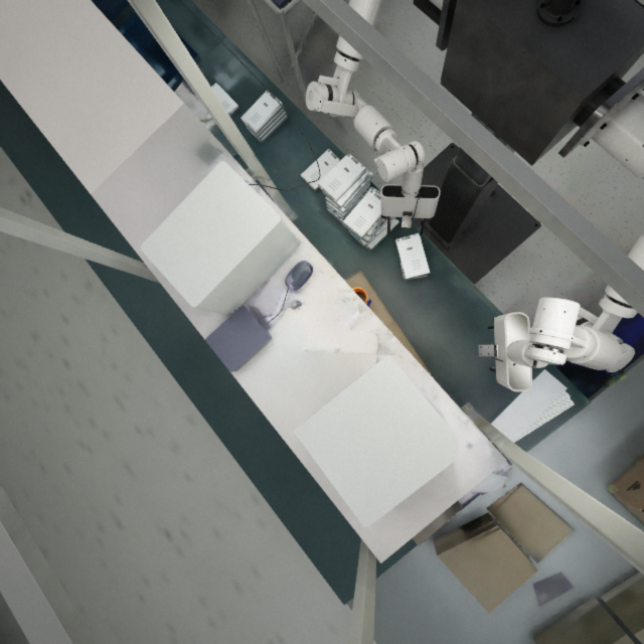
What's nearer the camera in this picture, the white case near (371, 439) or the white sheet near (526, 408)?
The white case.
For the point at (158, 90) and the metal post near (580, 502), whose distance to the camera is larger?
The point at (158, 90).
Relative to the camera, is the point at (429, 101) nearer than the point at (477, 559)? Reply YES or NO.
YES.
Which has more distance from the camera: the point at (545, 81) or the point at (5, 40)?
The point at (5, 40).
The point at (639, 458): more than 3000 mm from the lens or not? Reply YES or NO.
NO.
